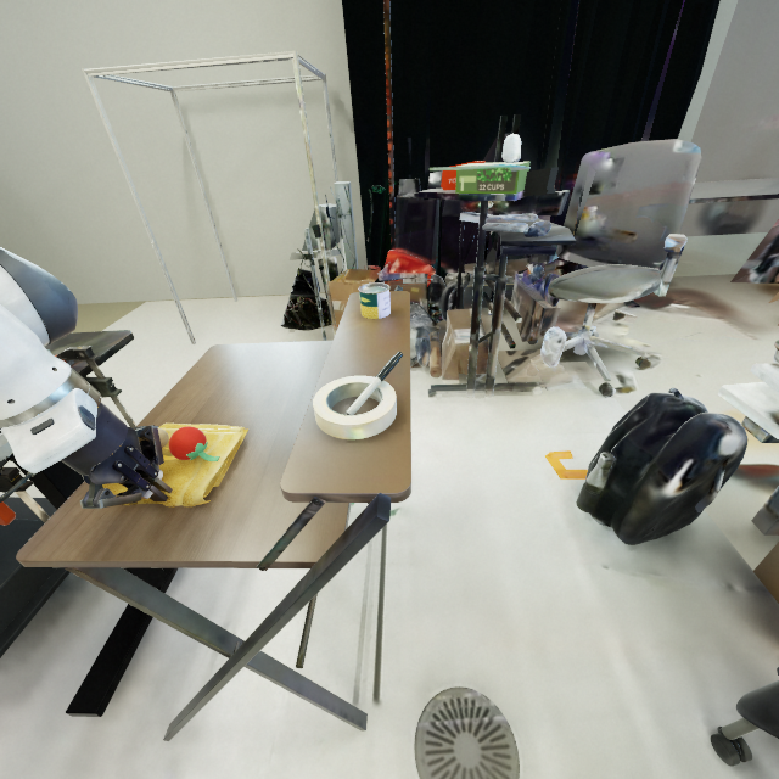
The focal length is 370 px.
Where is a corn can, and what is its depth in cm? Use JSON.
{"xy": [380, 295], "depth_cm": 75.1}
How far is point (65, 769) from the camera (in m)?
0.85
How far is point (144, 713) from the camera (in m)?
0.93
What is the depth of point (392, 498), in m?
0.40
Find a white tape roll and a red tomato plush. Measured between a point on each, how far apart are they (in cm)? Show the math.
White tape roll: pixel (349, 385), depth ~ 53.2 cm
Red tomato plush: pixel (181, 443), depth ~ 58.0 cm
Offset across the image ~ 28.2 cm
Depth offset = 58.0 - 53.2 = 4.8 cm
Straight-line distance = sqrt(offset across the image**2 + depth offset**2) = sqrt(28.2**2 + 4.8**2) = 28.6 cm
